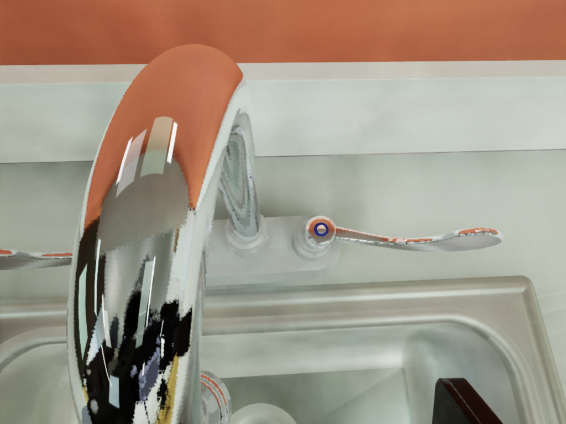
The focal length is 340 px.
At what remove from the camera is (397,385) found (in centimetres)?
36.3

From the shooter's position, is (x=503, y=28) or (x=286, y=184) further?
(x=286, y=184)

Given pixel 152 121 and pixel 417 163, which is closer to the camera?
pixel 152 121

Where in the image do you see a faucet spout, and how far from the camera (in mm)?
[161, 130], 51 mm

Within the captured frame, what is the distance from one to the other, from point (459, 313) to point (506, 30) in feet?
0.68

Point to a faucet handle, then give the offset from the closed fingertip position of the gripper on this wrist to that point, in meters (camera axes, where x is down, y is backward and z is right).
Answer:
(33, 259), offset (-0.023, -0.099, -0.148)

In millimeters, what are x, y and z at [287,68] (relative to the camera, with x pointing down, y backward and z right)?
(-96, -227, 3)

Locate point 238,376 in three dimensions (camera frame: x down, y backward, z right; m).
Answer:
(0.174, -0.360, -0.047)

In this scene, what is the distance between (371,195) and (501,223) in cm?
12.0

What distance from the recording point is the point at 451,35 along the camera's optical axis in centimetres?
21.3

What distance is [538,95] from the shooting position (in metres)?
0.25

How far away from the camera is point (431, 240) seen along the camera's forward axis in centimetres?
21.6

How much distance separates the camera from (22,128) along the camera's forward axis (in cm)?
25.9

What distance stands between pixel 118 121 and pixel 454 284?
0.30 meters

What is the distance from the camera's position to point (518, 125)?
0.29 m

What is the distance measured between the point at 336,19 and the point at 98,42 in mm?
143

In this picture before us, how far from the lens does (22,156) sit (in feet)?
0.98

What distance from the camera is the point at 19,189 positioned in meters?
0.30

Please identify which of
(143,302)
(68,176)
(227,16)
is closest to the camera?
(143,302)
